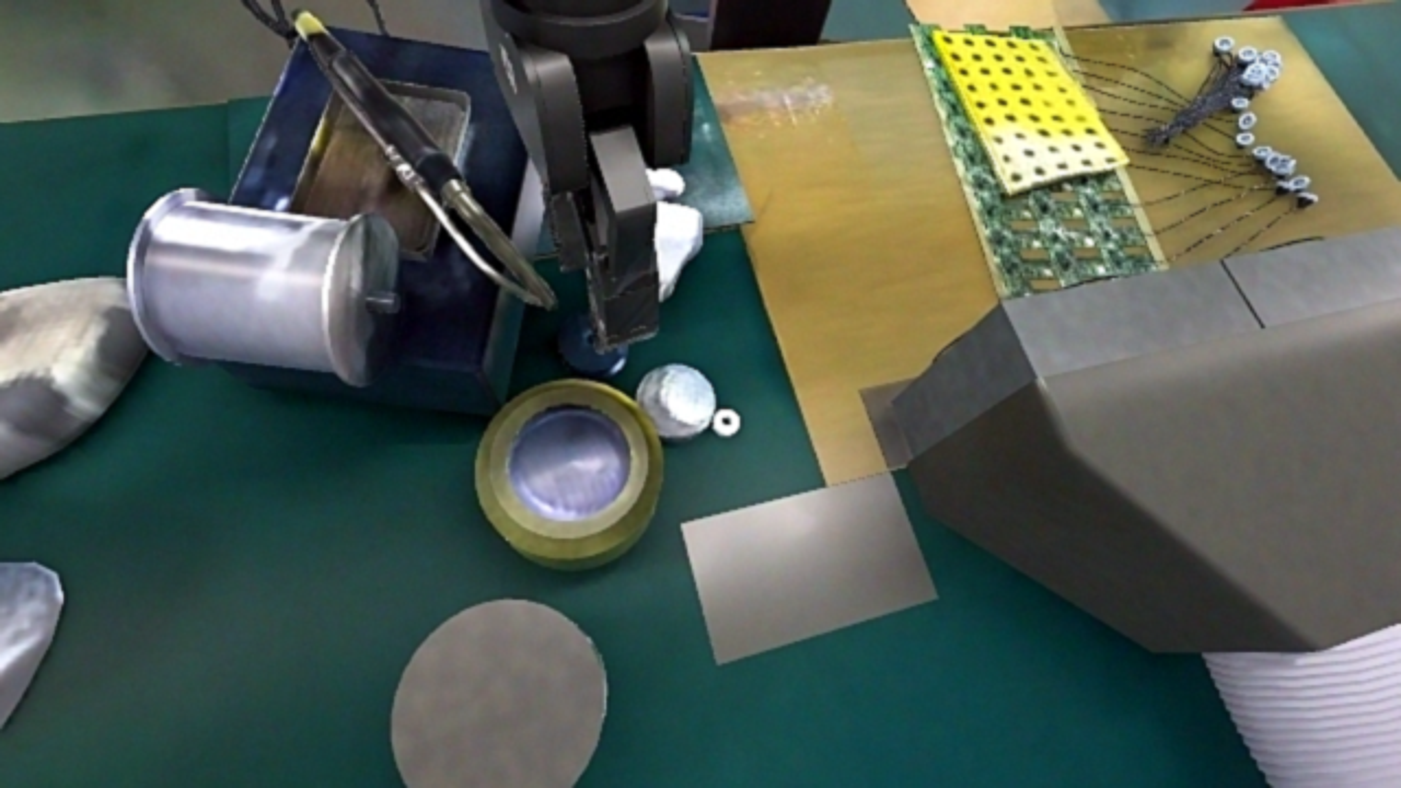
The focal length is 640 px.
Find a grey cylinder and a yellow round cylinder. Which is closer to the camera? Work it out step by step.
Grey cylinder: at (530, 714), depth ≈ 24.2 cm
Yellow round cylinder: at (572, 543), depth ≈ 29.2 cm
Depths: 24.2 < 29.2
Closer: grey cylinder
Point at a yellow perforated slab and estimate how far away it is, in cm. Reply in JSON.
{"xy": [1025, 141], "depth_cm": 48.4}
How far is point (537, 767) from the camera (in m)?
0.236
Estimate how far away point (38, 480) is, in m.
0.324
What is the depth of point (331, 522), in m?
0.334
